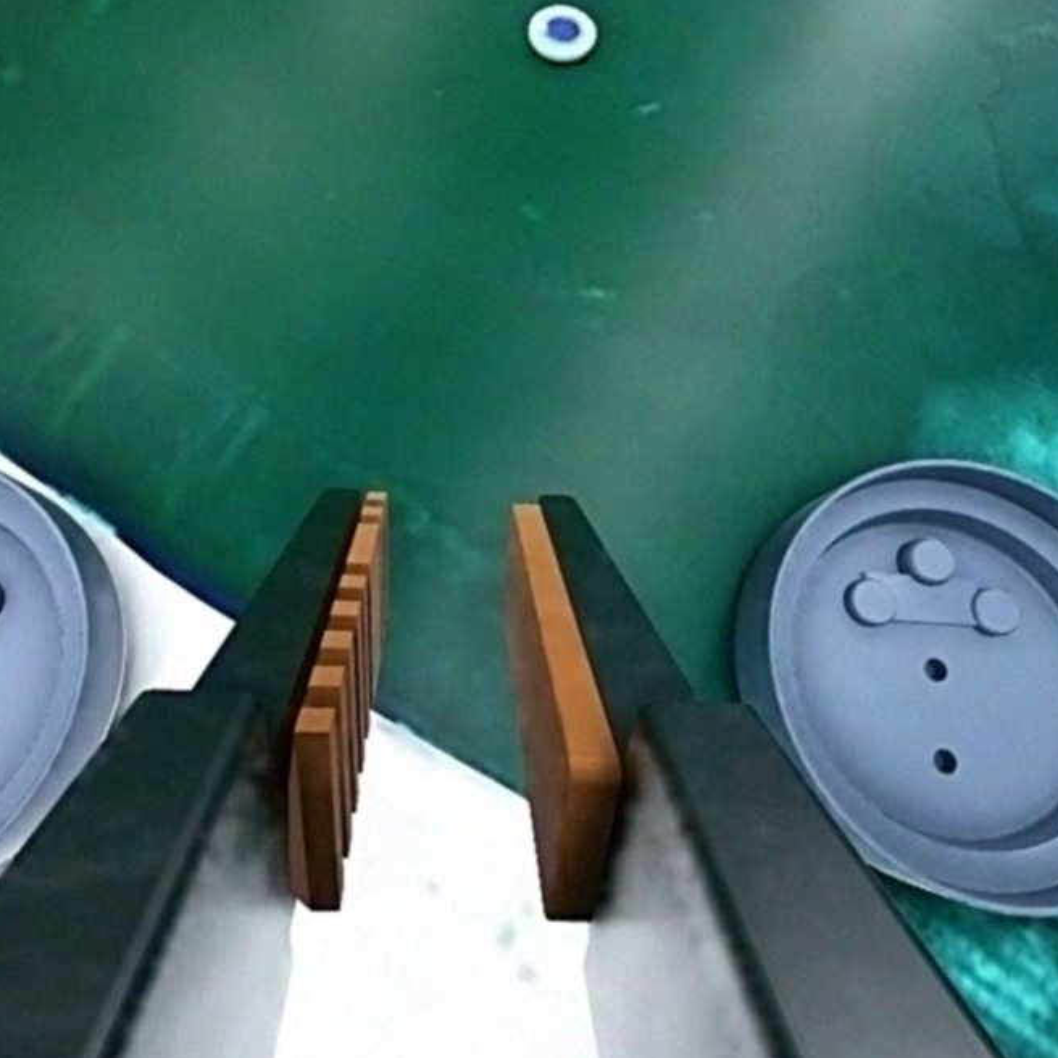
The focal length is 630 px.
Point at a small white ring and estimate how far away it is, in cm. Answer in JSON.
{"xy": [549, 26], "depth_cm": 13.7}
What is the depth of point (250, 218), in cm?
12.3
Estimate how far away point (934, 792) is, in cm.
9.5
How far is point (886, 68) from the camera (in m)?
0.14
